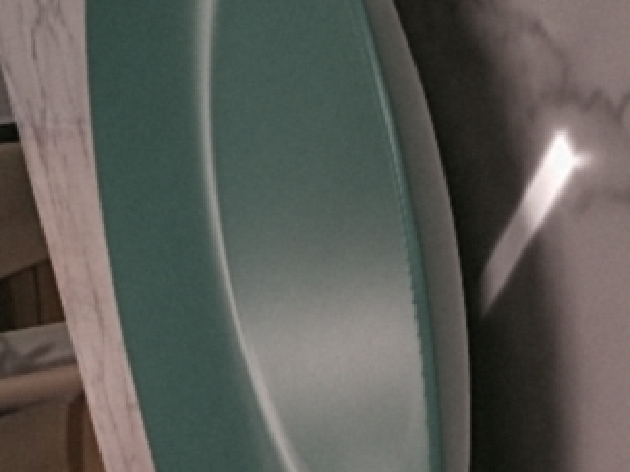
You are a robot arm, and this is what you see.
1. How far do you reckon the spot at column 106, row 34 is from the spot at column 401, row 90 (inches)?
6.1 inches
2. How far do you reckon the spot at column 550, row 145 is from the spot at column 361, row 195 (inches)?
2.1 inches
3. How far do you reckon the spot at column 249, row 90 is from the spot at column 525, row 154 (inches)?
3.8 inches
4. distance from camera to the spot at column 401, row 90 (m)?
0.158 meters
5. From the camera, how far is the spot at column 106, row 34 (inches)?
11.8 inches
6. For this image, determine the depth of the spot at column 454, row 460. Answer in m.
0.161 meters
